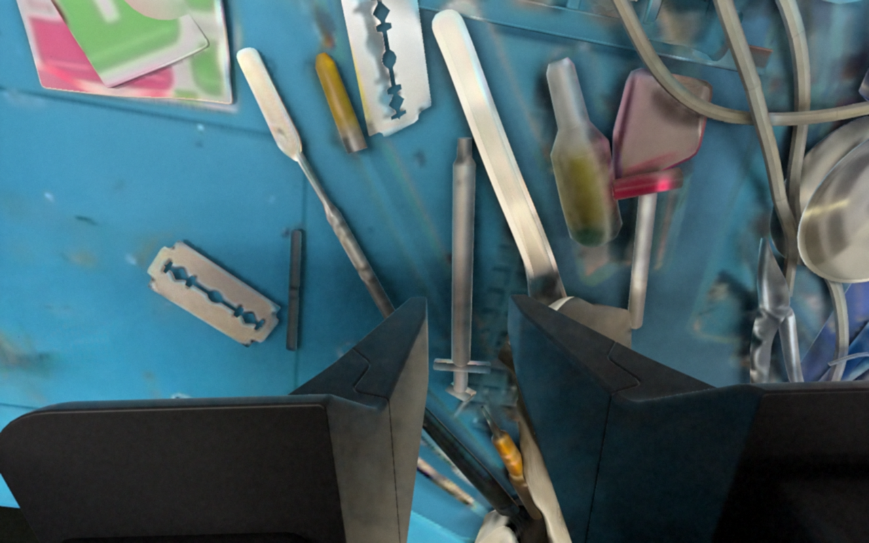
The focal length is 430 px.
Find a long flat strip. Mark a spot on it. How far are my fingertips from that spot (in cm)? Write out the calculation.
Where the fingertips would meet: pixel (467, 315), depth ≈ 11.1 cm
Long flat strip: pixel (499, 172), depth ≈ 12.1 cm
Forward = object depth - fingertip depth = 12.1 - 11.1 = 1.0 cm
Right of the fingertips ≈ 1.0 cm
Down from the fingertips ≈ -4.0 cm
Total distance = sqrt(forward^2 + right^2 + down^2) = sqrt(1.0^2 + 1.0^2 + (-4.0)^2) = 4.2 cm
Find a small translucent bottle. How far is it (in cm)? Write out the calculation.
Location: (584, 174)
Edges: (564, 57), (596, 246)
Size in pixels = sqrt((596 - 564)^2 + (246 - 57)^2) = 192 px
Physical size ≈ 5.1 cm
Depth = focal length * physical size / size in pixels = 430 * 5.1 / 192 = 11.4 cm
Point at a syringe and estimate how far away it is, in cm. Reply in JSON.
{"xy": [458, 332], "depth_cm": 14.3}
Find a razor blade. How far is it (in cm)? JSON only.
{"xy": [213, 275], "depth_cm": 14.0}
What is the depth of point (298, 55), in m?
0.115
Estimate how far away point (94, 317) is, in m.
0.149
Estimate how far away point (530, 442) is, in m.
0.165
